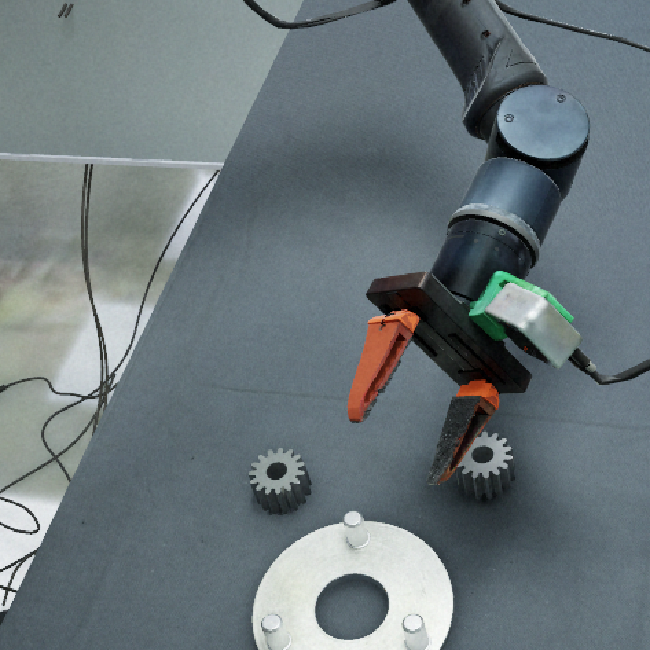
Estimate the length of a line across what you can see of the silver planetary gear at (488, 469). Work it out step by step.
Actual size: about 4.2 cm
Edge pixels: (474, 491), (507, 442)
Apparent size = sqrt((507 - 474)^2 + (491 - 442)^2) = 59 px
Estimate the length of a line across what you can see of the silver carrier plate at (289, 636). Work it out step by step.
Actual size: about 13.3 cm
Edge pixels: (259, 585), (451, 585)
Apparent size = 451 - 259 = 192 px
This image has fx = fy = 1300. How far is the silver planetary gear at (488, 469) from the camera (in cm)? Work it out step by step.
Depth = focal length * actual size / apparent size = 1300 * 4.2 / 59 = 92.5 cm
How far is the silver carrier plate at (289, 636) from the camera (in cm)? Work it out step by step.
Depth = focal length * actual size / apparent size = 1300 * 13.3 / 192 = 90.1 cm
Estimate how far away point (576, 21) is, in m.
1.279
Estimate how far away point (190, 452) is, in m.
1.005
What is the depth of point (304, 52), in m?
1.334
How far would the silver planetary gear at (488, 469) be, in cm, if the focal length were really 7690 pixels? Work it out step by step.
Depth = focal length * actual size / apparent size = 7690 * 4.2 / 59 = 547.4 cm
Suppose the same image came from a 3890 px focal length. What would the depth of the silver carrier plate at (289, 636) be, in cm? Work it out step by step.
Depth = focal length * actual size / apparent size = 3890 * 13.3 / 192 = 269.5 cm
